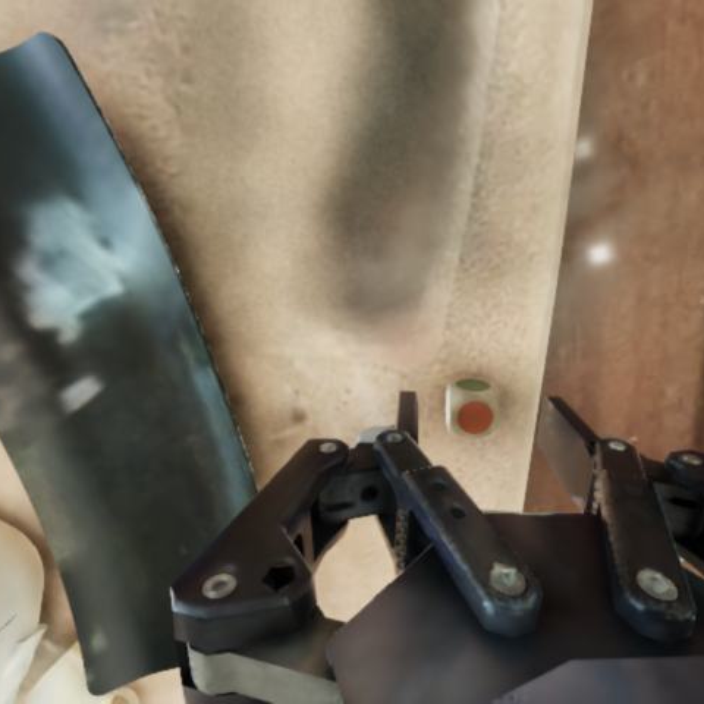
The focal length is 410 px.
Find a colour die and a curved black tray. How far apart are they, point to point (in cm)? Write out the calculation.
Colour die: at (468, 396), depth ~ 16.9 cm
Curved black tray: at (68, 393), depth ~ 18.6 cm
Offset in the image plane ~ 17.8 cm
Depth offset = 18.6 - 16.9 = 1.7 cm
Total distance = sqrt(offset in the image plane**2 + depth offset**2) = sqrt(17.8**2 + 1.7**2) = 17.9 cm
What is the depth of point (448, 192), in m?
0.17
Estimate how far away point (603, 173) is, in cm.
17.2
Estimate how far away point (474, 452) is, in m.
0.20
